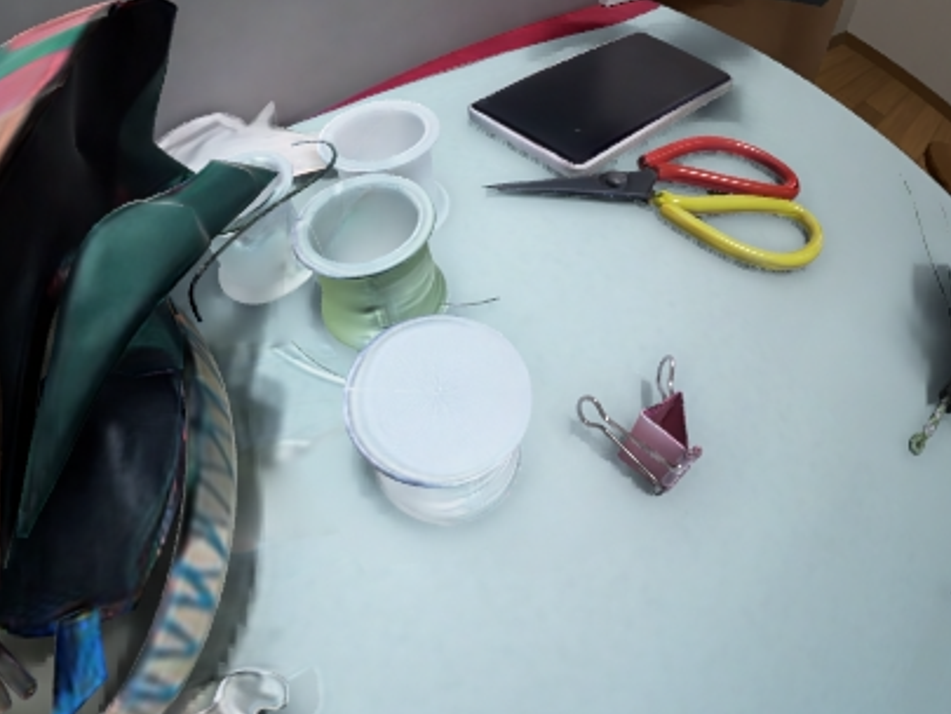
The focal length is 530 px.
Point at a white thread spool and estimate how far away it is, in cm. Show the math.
Position in the image: (435, 391)
Endpoints: (368, 464), (525, 365)
Size in pixels = √((525 − 368)² + (464 − 365)²) = 186 px
True size ≈ 4.7 cm
Depth = focal length × true size / size in pixels = 530 × 4.7 / 186 = 13.4 cm
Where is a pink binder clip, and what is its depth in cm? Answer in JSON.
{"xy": [661, 433], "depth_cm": 13.5}
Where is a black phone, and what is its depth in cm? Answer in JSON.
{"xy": [646, 95], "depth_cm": 22.6}
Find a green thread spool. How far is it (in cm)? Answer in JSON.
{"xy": [339, 224], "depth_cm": 18.1}
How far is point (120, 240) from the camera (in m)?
0.10
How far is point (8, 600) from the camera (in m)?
0.11
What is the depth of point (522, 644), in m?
0.15
